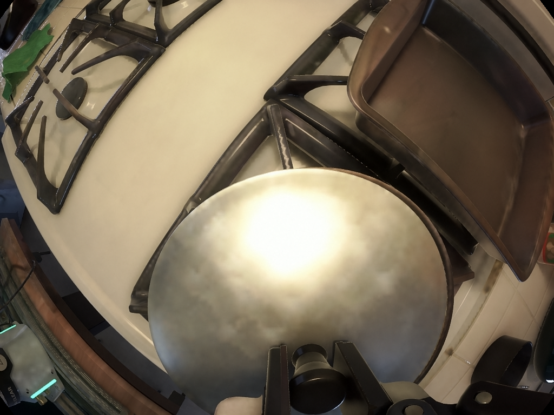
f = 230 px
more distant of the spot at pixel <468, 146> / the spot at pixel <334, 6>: the spot at pixel <334, 6>
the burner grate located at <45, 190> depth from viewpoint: 16.8 cm
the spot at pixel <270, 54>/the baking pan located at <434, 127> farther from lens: the spot at pixel <270, 54>
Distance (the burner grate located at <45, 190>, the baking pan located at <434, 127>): 40.1 cm
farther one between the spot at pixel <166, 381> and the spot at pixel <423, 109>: the spot at pixel <166, 381>
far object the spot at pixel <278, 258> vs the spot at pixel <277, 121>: the spot at pixel <277, 121>
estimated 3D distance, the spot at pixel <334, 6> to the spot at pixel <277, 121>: 19.9 cm
